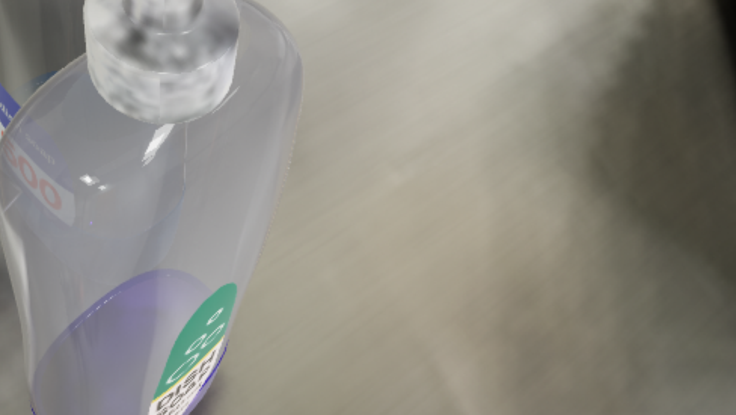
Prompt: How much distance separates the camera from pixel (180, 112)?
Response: 15.5cm from the camera.

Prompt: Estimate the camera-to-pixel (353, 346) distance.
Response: It's 41.5cm away.

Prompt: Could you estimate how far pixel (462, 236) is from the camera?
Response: 46.1cm.

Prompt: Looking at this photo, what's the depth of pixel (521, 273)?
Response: Close to 46.1cm.

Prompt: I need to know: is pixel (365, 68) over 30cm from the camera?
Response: yes

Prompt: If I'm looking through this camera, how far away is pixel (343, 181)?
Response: Depth: 45.6cm.

